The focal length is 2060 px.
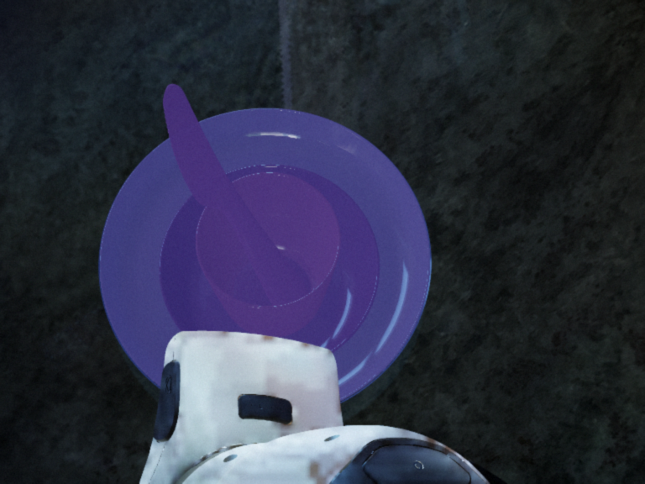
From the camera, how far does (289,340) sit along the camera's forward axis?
783 millimetres

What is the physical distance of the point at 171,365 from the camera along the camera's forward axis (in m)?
0.77

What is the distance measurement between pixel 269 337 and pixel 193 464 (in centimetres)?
6.5

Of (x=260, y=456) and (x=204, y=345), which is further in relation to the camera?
(x=204, y=345)

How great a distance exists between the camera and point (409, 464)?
2.058 feet

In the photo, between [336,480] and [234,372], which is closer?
[336,480]

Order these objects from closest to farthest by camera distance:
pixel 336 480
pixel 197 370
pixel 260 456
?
pixel 336 480
pixel 260 456
pixel 197 370

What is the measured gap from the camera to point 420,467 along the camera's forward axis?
2.061 feet

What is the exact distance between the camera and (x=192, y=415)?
75.0 cm

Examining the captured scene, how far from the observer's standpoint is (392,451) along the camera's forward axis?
62.9 cm

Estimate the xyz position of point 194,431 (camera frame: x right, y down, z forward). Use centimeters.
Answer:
(-4.7, 6.9, 74.7)

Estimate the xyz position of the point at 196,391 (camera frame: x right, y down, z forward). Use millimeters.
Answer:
(-46, 55, 755)

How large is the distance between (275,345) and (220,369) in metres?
0.03

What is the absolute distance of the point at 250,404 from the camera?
2.490 feet

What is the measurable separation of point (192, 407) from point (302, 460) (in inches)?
4.82

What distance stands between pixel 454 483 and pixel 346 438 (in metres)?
0.04

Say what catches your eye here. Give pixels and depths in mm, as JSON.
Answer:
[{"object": "purple plastic utensil", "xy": [190, 150], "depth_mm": 1065}]

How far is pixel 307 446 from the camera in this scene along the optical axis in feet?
2.12
